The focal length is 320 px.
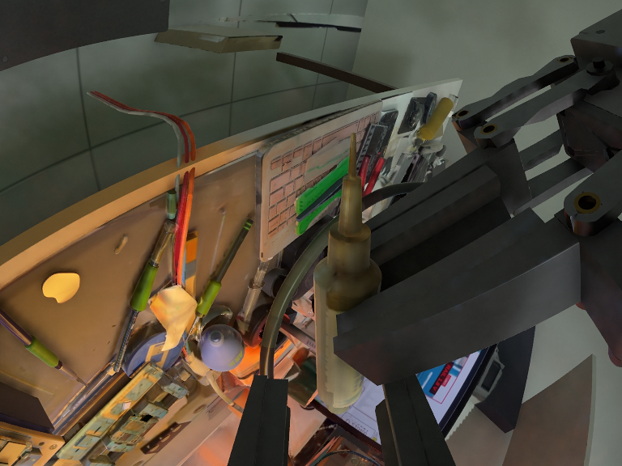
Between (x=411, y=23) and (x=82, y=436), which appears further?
(x=411, y=23)

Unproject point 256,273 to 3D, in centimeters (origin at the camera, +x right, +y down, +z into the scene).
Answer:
(-6.8, 5.1, 38.9)

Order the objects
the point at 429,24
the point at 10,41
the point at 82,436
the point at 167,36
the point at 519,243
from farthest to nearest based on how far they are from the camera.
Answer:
the point at 429,24 → the point at 167,36 → the point at 10,41 → the point at 82,436 → the point at 519,243

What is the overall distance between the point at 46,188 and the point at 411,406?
3.428 ft

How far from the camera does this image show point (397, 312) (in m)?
0.067

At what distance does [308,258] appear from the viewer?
384mm

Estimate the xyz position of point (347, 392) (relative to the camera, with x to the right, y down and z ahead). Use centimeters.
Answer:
(1.3, 5.8, 10.4)

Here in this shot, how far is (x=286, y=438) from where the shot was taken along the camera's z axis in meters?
0.096

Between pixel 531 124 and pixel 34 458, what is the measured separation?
6.364 ft

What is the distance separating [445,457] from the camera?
2.73 inches

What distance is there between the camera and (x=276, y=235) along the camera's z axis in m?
0.360

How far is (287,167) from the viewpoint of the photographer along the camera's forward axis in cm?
30.9

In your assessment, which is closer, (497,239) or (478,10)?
(497,239)

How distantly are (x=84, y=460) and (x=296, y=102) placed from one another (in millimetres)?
1621

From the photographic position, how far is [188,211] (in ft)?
0.724

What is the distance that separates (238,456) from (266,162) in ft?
0.802

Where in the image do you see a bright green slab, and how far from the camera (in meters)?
[311, 192], 0.366 meters

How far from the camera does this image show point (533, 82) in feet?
0.269
